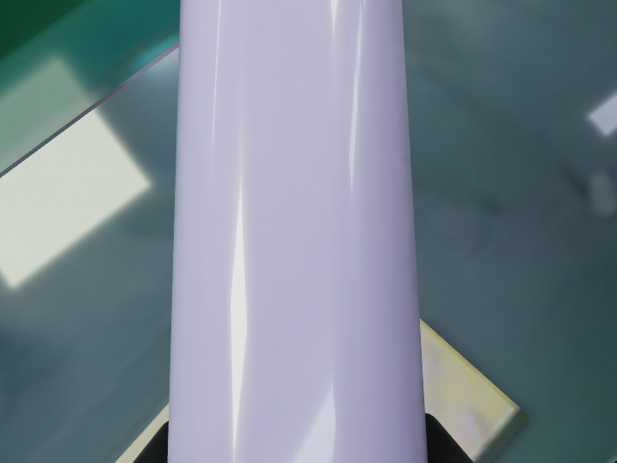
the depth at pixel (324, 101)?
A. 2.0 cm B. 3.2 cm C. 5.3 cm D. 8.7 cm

D

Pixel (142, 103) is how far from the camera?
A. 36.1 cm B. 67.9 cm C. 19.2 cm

A

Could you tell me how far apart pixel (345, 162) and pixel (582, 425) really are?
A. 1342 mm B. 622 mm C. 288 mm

C

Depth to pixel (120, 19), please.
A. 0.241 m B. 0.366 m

B

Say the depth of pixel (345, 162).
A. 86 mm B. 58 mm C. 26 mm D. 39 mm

A

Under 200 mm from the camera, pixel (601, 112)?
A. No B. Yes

A

